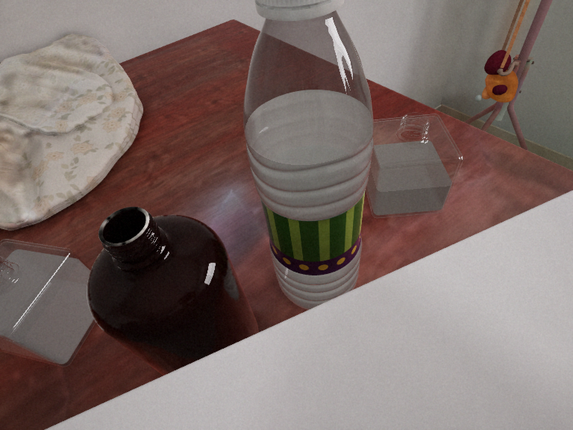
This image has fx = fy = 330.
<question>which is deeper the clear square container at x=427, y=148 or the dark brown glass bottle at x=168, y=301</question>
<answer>The clear square container.</answer>
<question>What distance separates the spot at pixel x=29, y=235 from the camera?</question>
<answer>35.4 cm.</answer>
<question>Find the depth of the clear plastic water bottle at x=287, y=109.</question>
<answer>13.1 cm.</answer>
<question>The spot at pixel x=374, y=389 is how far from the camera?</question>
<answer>10.8 cm.</answer>
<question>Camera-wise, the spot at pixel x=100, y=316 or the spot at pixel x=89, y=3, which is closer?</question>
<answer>The spot at pixel x=100, y=316.</answer>
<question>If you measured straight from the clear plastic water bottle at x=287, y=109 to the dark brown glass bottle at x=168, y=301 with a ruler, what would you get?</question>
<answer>10.0 cm.</answer>
